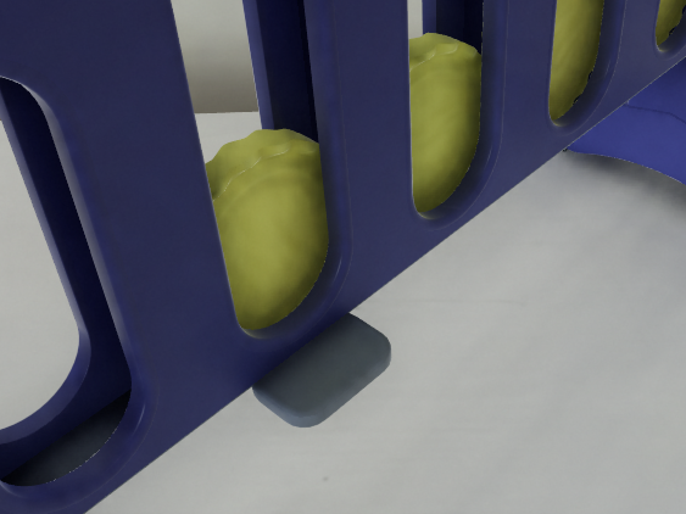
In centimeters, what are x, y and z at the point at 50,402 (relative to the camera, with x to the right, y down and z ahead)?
(-3.9, 2.0, 12.7)

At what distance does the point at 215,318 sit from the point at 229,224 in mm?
13

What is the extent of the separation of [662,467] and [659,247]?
0.064 meters

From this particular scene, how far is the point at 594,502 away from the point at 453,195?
6.4 cm

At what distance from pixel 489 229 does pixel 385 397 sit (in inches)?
2.33

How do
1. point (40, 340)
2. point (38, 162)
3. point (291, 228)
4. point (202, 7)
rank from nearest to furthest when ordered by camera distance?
point (38, 162) < point (291, 228) < point (40, 340) < point (202, 7)

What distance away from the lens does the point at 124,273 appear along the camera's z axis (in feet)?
0.344

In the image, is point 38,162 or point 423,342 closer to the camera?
point 38,162

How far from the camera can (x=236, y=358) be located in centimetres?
12.7

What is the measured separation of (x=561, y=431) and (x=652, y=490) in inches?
0.81

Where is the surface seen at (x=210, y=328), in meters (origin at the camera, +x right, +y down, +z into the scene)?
(-0.017, 0.009, 0.120)

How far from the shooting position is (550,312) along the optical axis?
208mm

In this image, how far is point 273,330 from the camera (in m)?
0.133

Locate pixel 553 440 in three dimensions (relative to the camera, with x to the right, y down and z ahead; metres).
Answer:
(0.041, 0.036, 0.181)

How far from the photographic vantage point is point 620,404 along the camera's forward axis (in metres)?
0.187

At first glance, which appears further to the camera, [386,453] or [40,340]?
[40,340]

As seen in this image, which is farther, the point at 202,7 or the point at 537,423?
the point at 202,7

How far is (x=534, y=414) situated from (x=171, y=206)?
0.349 feet

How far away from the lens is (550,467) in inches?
6.96

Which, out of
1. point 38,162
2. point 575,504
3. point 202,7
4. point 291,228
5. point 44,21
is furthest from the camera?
point 202,7

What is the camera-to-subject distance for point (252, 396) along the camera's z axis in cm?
19.6

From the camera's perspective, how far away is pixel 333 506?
17.4 cm

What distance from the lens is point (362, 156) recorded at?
127 mm
